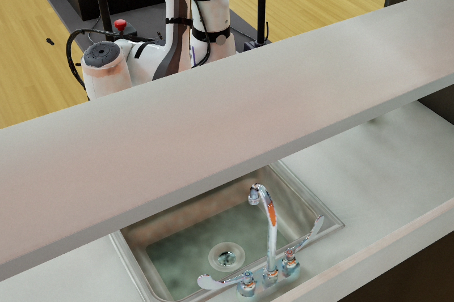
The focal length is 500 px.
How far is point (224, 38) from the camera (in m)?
1.51
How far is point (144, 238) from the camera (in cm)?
128.2
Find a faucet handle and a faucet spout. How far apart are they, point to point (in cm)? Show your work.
Faucet handle: at (207, 281), depth ≈ 96.0 cm
Faucet spout: at (253, 195), depth ≈ 98.6 cm
Offset in the image plane ≈ 18.2 cm
Depth offset = 98.6 - 96.0 = 2.6 cm
Straight-line distance = √(offset in the image plane² + depth offset²) = √(18.2² + 2.6²) = 18.4 cm
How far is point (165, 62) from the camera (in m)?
0.98
